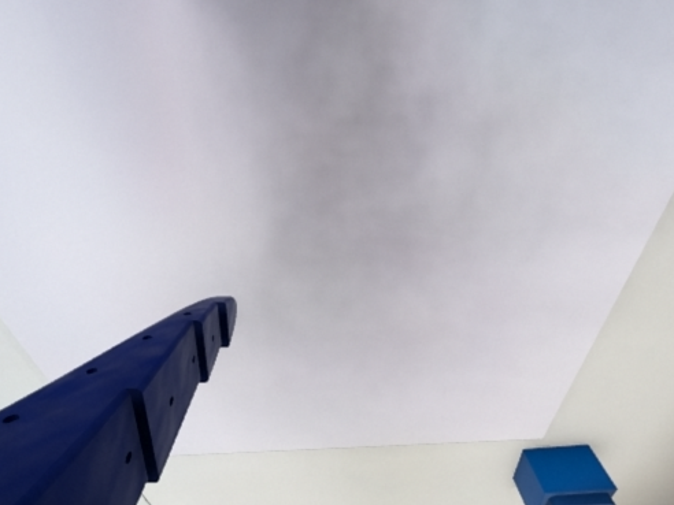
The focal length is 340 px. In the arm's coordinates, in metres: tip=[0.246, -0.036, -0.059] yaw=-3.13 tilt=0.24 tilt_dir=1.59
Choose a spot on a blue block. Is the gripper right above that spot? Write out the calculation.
Blue block: pixel (548, 485)
Where the gripper would land: (303, 254)
Gap right in the image ≈ 0.110 m
Gap up in the image ≈ -0.117 m
Image right, in the arm's axes = (cos(yaw), sin(yaw)) = (cos(-3.13), sin(-3.13)) = (-1.000, -0.012)
Image up, in the arm's axes = (-sin(yaw), cos(yaw)) = (0.012, -1.000)
Move = gap right * image right + gap up * image up = 0.110 * (-1.000, -0.012) + (-0.117) * (0.012, -1.000) = (-0.111, 0.116) m
New position = tip + move = (0.246, -0.036) + (-0.111, 0.116) = (0.135, 0.080) m
Length of the move = sqrt((-0.111)^2 + 0.116^2) = 0.161 m
Lined up (within 0.02 m)? 0.161 >= 0.02, so no
